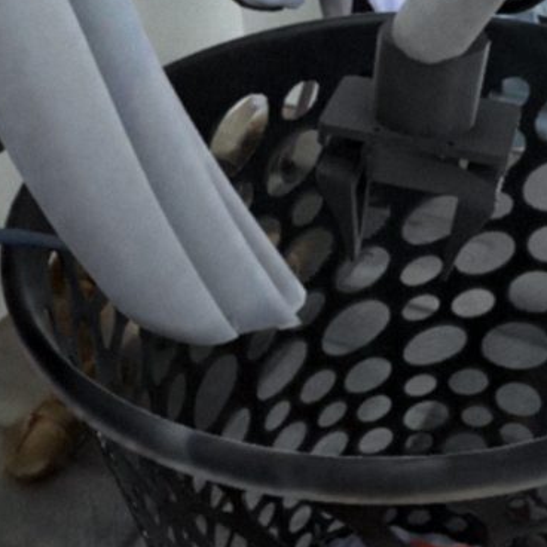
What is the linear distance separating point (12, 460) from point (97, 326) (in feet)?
1.89

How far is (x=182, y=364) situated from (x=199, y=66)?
22.4 centimetres

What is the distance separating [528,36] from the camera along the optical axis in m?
0.70

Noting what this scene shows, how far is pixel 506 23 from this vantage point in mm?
705

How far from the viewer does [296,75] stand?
0.74 meters

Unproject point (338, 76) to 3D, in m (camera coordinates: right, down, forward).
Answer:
(0.046, -0.141, 0.746)

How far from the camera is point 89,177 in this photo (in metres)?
0.31

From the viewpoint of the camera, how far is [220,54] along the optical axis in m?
0.71

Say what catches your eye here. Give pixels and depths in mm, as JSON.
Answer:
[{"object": "black laundry basket", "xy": [488, 520], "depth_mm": 454}]

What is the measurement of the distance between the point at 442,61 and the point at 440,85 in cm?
1.3

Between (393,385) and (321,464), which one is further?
(393,385)

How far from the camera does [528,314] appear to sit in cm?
81.1

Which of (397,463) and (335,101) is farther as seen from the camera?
(335,101)

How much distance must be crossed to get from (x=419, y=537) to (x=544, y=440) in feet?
1.99

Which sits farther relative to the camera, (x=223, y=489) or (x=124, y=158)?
(x=223, y=489)

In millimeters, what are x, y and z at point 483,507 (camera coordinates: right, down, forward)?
(91, 102, 447)

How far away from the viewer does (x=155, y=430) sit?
0.44 meters

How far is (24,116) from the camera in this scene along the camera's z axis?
300mm
